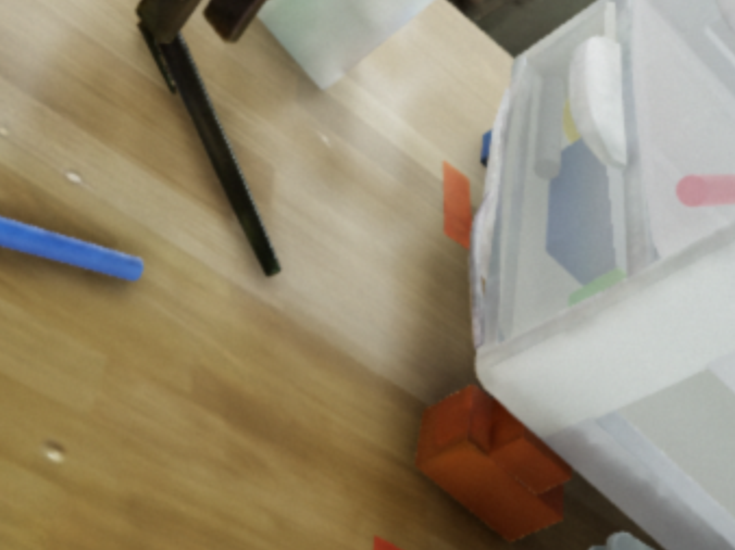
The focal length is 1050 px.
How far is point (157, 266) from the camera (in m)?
0.42
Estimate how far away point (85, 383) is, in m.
0.36
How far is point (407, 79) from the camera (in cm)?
65.7
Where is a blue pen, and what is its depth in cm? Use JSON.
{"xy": [38, 246], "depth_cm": 37.1}
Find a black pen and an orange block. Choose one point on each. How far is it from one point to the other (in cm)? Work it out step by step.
Black pen: at (248, 222), depth ≈ 46.2 cm
Orange block: at (457, 427), depth ≈ 45.5 cm
Difference across the image ≈ 12.6 cm
Depth difference = 46.2 - 45.5 = 0.7 cm
Distance = √(difference across the image² + depth difference²) = √(12.6² + 0.7²) = 12.6 cm
